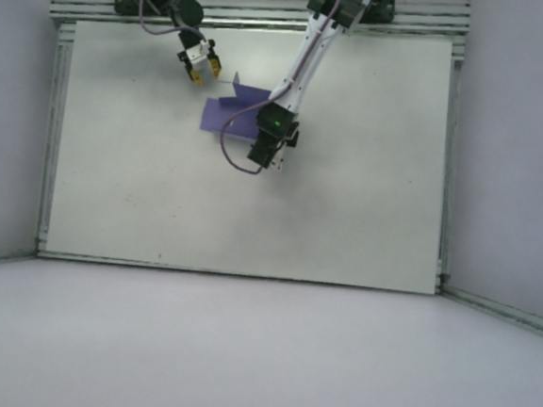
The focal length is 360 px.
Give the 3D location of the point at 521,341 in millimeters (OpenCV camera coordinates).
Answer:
(405, 225, 627)

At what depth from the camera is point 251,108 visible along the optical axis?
73.8 cm

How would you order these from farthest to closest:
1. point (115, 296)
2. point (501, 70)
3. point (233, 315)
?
point (501, 70) > point (115, 296) > point (233, 315)

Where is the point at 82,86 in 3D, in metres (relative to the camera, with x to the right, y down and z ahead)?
(-0.569, -0.352, 1.054)

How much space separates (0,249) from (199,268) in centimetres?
54.0

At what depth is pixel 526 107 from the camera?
80.3 cm

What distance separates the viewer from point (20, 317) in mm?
484

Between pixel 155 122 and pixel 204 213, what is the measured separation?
12.09 inches

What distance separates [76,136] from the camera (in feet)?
3.42

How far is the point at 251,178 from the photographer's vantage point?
3.401 feet

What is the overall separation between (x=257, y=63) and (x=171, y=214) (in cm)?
50.5

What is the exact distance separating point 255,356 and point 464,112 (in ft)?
3.10

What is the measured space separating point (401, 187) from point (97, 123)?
89.3 centimetres

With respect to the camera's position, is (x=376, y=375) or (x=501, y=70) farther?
(x=501, y=70)

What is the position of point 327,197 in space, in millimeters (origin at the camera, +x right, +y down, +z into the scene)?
(153, -17, 1033)

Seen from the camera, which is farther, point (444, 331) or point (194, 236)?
point (194, 236)

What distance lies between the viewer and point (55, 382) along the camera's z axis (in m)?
0.31

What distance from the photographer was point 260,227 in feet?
3.37

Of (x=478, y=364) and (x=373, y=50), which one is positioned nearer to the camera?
(x=478, y=364)

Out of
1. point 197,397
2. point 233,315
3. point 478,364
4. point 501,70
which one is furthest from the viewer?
point 501,70

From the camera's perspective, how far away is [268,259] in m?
1.02

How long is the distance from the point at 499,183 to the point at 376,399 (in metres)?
0.71

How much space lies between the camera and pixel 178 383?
335 millimetres
